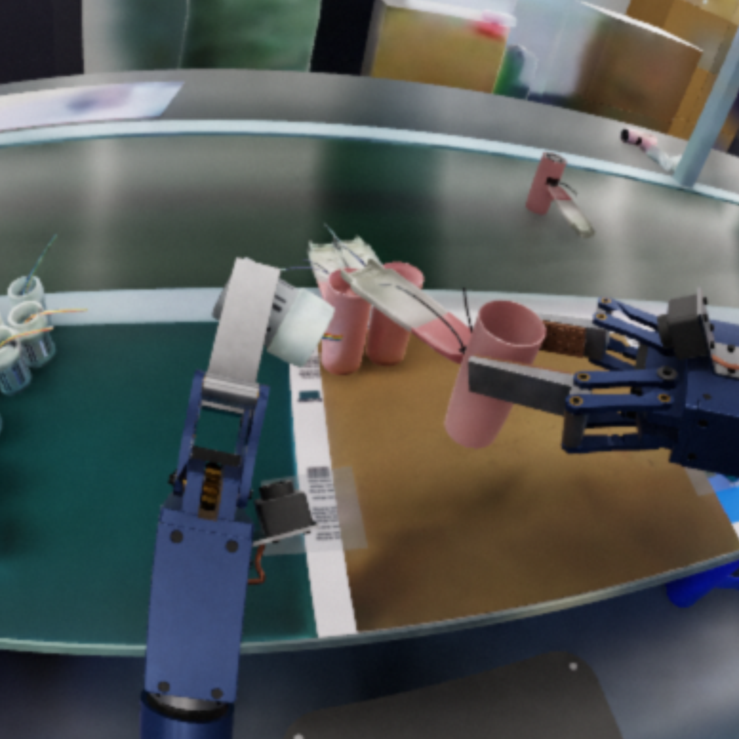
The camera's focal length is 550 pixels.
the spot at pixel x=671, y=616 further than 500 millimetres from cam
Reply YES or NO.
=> YES.
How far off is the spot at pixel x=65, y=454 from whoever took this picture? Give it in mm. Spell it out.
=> Three hundred ninety-nine millimetres.
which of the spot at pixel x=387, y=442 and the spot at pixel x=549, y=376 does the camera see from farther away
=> The spot at pixel x=387, y=442.
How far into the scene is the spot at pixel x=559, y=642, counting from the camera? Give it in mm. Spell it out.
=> One thousand eighty-nine millimetres.
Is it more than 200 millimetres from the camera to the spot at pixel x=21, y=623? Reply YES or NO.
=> YES.
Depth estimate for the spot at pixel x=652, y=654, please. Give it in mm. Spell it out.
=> One thousand sixty-seven millimetres.
